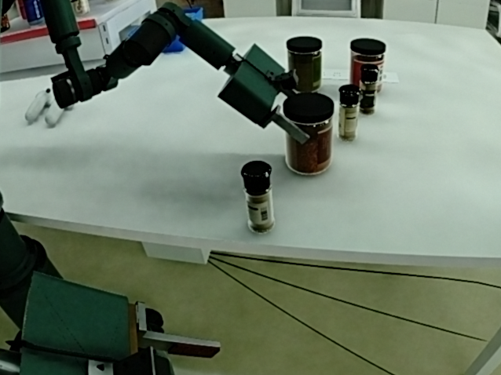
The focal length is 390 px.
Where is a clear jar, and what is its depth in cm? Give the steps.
Pixel: (305, 161)
Opposite edges: (285, 144), (332, 144)
Size in the image = 332 - 285 = 47 px
Actual size ≈ 8.0 cm
Distance from the camera = focal length · actual size / size in the image = 390 · 8.0 / 47 = 66.4 cm
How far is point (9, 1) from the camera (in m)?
0.517
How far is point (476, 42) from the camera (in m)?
1.230
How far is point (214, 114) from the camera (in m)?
0.861
